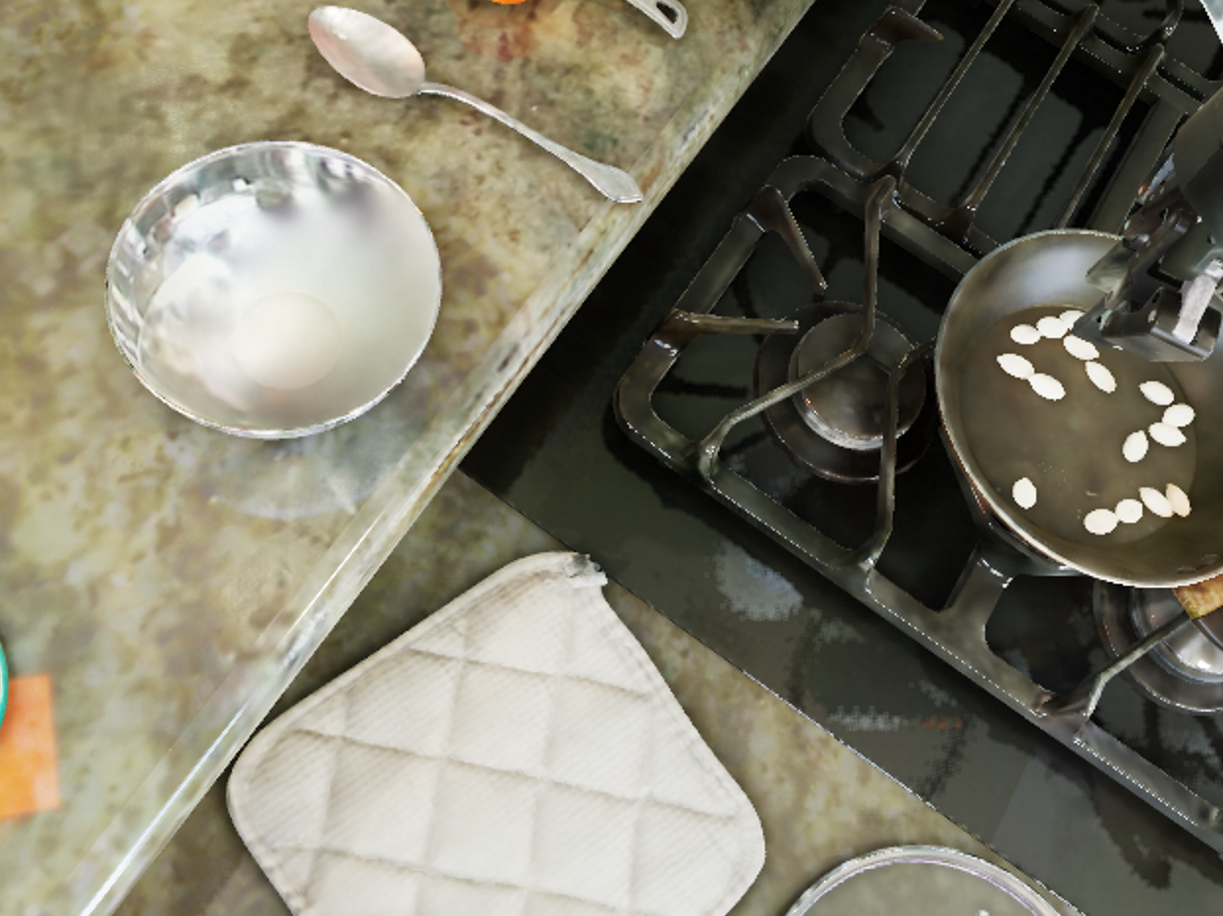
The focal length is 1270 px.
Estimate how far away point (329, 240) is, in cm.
53.6
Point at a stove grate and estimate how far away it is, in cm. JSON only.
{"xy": [964, 645], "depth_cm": 67.0}
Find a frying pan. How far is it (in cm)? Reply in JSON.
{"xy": [993, 297], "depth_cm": 71.6}
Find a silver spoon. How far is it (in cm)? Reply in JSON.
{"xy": [390, 73], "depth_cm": 59.4}
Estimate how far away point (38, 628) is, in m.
0.47
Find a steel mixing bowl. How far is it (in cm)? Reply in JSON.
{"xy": [248, 234], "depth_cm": 52.9}
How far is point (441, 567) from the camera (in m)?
0.67
